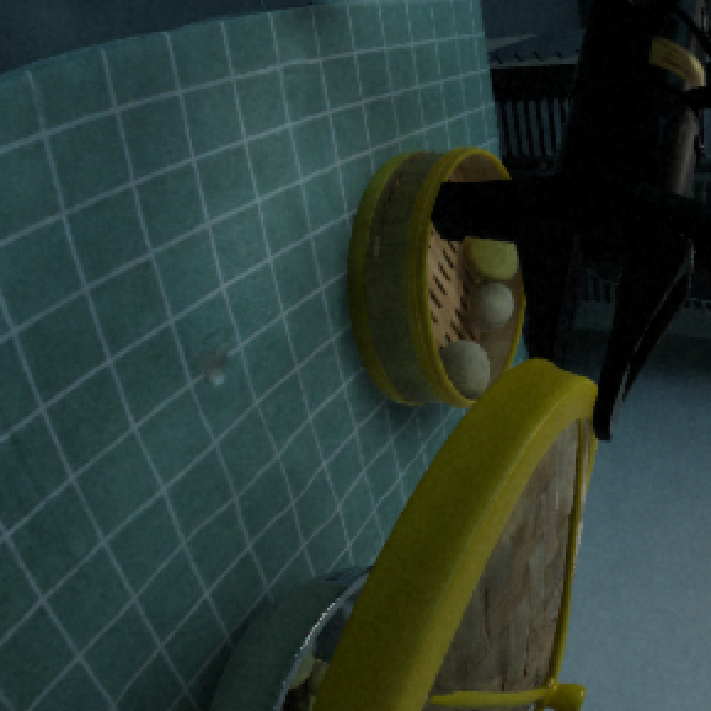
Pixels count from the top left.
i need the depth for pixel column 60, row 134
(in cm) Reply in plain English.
32.3 centimetres or so.
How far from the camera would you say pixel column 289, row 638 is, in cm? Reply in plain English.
Depth: 40.4 centimetres.
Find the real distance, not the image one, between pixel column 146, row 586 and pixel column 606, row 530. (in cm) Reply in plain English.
Roughly 59.9 centimetres.
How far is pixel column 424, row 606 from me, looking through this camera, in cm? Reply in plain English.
Somewhere near 15.2 centimetres.
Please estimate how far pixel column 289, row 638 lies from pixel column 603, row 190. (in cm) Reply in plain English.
Estimated: 30.2 centimetres.
